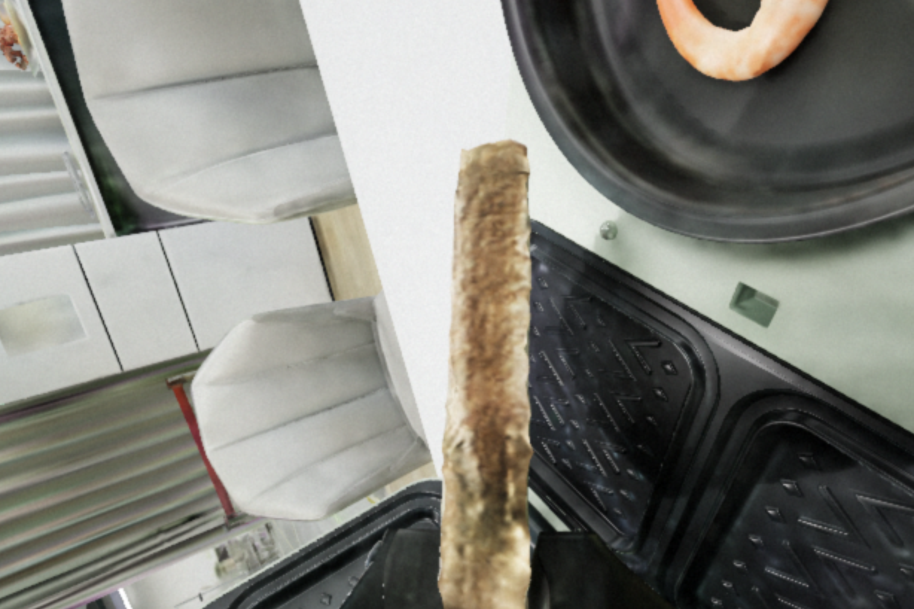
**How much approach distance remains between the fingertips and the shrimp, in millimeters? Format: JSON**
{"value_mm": 35}

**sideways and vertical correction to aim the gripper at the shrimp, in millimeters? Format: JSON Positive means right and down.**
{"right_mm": 70, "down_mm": -120}

